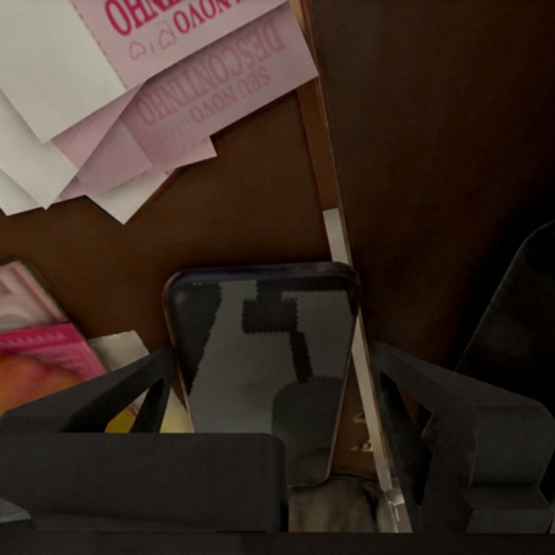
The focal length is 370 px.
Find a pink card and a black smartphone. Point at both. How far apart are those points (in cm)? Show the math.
Pink card: at (79, 358), depth ≈ 16.4 cm
Black smartphone: at (279, 345), depth ≈ 15.5 cm
Difference in the image plane ≈ 9.0 cm
Depth difference = 16.4 - 15.5 = 0.9 cm
Total distance = √(difference in the image plane² + depth difference²) = √(9.0² + 0.9²) = 9.0 cm
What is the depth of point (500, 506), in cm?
8.7
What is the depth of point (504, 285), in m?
0.138
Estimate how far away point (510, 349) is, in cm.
13.2
